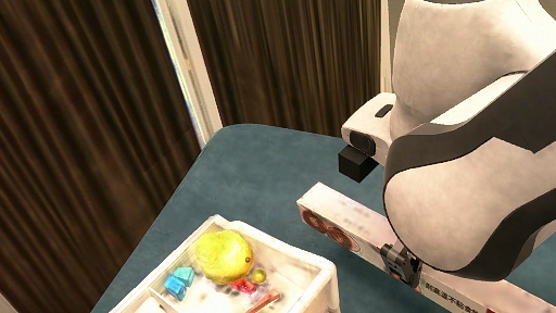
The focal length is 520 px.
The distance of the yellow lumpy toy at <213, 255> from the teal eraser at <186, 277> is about 41 mm.
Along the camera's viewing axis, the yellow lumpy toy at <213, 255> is 467 mm out.
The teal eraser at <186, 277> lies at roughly 486 mm from the camera.
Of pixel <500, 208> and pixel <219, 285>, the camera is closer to pixel <500, 208>.
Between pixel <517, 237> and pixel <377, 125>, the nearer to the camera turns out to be pixel <517, 237>.
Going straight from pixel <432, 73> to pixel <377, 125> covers 111 mm.
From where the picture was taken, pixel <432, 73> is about 358 mm away.
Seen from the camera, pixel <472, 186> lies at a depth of 259 mm.
